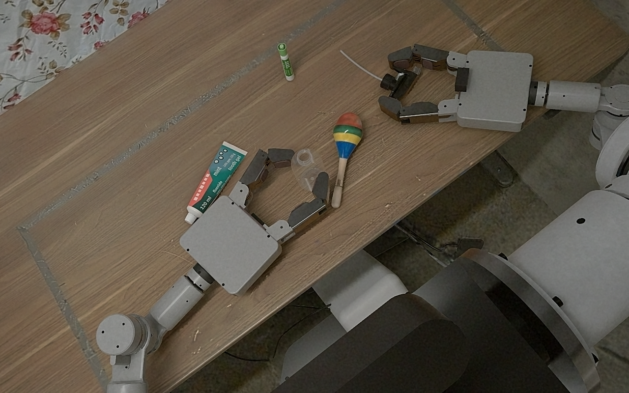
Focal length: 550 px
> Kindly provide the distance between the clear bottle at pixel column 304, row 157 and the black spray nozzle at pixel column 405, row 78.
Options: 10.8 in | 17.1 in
10.8 in
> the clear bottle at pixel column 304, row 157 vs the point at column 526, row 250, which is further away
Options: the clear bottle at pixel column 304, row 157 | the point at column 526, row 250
the clear bottle at pixel column 304, row 157
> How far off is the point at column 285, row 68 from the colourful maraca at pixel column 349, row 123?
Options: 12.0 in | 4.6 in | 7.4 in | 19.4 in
7.4 in
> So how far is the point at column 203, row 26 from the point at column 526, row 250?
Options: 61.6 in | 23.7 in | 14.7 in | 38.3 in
38.3 in
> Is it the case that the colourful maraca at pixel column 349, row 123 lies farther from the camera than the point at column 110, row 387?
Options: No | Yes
Yes
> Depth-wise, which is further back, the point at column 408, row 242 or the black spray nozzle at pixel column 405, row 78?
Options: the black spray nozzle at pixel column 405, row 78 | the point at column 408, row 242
the point at column 408, row 242
